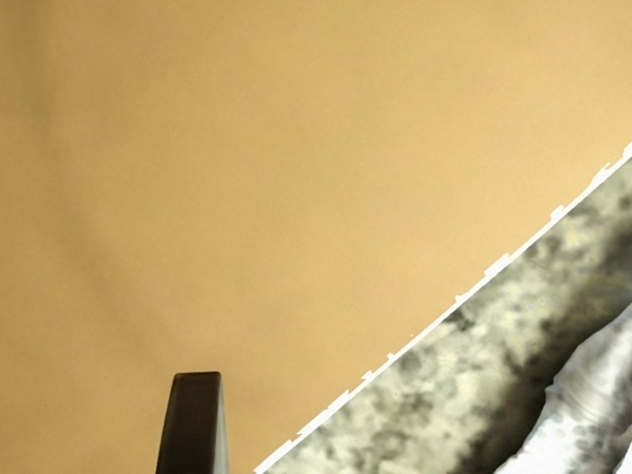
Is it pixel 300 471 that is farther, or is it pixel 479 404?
pixel 300 471

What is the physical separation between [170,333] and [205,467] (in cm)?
20.1

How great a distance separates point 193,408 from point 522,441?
24.8 cm

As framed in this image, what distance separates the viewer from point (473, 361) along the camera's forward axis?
35.5 cm

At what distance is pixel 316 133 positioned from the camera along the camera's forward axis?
281mm

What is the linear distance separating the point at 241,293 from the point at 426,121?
81 millimetres

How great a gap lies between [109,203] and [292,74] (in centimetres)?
7.2

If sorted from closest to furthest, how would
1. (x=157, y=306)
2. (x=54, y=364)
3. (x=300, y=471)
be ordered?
(x=157, y=306), (x=54, y=364), (x=300, y=471)

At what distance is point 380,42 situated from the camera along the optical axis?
0.866 ft

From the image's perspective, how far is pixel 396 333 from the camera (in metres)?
0.31

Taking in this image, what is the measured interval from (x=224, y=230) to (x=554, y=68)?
0.10 metres

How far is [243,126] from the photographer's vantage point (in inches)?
11.17

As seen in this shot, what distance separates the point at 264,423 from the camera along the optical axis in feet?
1.10

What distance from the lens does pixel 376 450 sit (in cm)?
38.3

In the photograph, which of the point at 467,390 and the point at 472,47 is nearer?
the point at 472,47

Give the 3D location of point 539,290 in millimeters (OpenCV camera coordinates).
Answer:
(72, 17, 336)

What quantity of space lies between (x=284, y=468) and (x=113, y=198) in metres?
0.14

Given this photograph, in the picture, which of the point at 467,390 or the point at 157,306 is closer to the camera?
the point at 157,306

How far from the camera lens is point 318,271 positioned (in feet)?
0.99

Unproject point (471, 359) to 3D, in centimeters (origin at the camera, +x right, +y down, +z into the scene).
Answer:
(5.3, 4.2, 35.5)

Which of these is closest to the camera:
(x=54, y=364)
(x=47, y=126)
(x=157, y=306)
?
(x=47, y=126)

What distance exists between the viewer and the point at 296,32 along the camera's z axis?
0.27 meters

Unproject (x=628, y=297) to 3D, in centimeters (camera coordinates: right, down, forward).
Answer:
(10.0, 1.9, 33.1)
